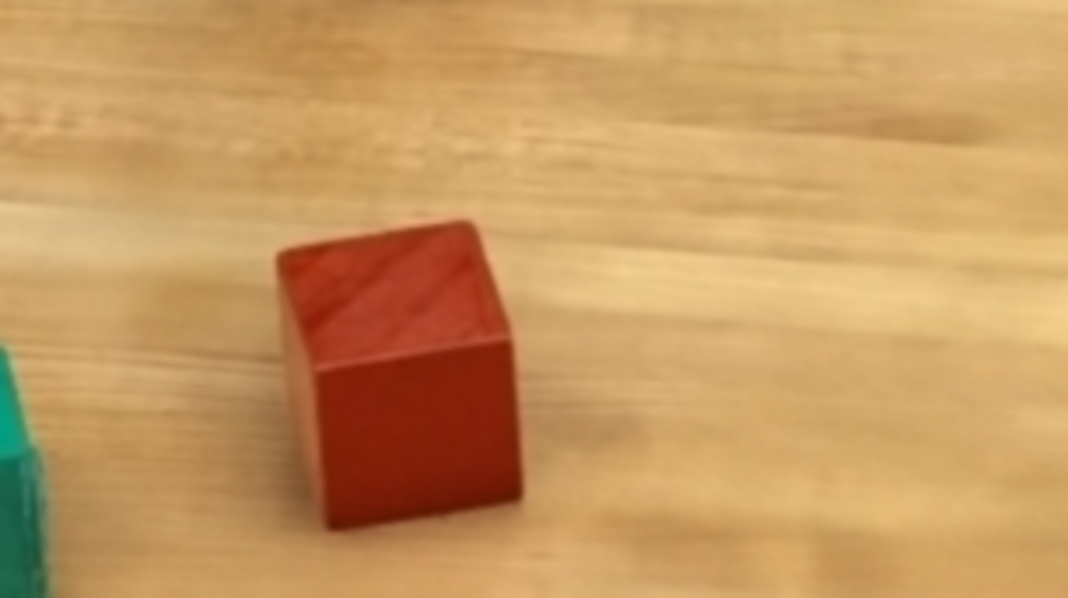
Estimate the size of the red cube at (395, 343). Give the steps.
Real span ≈ 7.0 cm
Edges: (378, 234), (423, 517)
Span in pixels = √((423 - 378)² + (517 - 234)²) = 287 px
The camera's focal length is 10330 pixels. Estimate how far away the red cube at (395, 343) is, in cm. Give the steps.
Depth = focal length × real span / span in pixels = 10330 × 7.0 / 287 = 252.0 cm
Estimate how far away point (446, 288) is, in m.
2.497
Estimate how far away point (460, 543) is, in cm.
249.6
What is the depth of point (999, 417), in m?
2.522
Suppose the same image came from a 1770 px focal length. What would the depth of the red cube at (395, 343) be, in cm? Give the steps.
Depth = focal length × real span / span in pixels = 1770 × 7.0 / 287 = 43.2 cm
